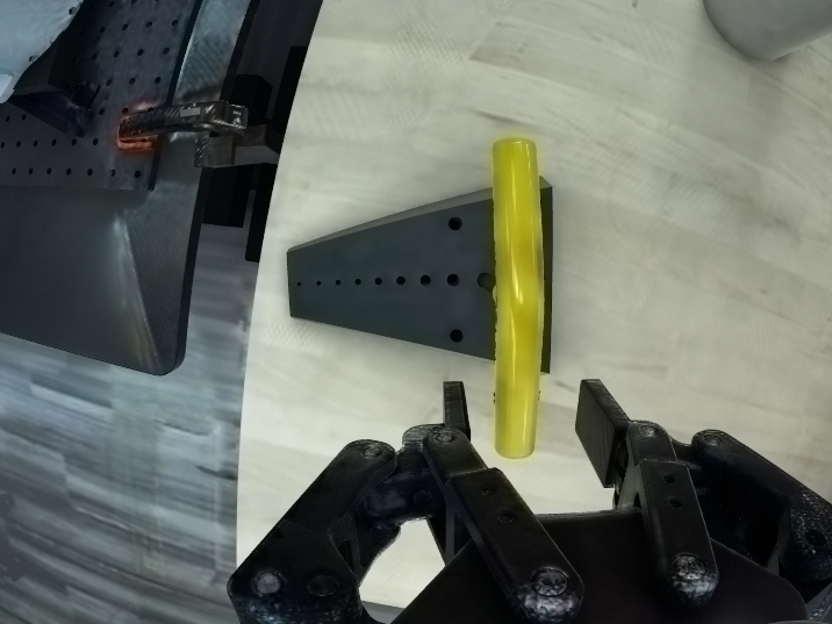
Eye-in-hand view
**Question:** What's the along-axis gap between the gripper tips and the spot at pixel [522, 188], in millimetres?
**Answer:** Approximately 26 millimetres.

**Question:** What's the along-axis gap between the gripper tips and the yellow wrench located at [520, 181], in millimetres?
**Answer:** Approximately 27 millimetres.

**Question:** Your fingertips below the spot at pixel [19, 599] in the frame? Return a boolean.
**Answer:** False.

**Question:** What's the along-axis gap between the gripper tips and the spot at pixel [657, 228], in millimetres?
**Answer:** Approximately 209 millimetres.

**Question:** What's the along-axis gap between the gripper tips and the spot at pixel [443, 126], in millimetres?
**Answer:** Approximately 221 millimetres.

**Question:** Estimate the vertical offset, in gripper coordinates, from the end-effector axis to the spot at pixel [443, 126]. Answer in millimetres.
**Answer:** It's 119 millimetres up.

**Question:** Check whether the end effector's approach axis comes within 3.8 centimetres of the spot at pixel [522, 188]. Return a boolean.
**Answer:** false

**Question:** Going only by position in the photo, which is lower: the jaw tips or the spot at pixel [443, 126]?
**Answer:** The jaw tips are lower in the photo.

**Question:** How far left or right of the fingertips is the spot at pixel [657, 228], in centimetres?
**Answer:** Maybe 15.0 centimetres to the right.

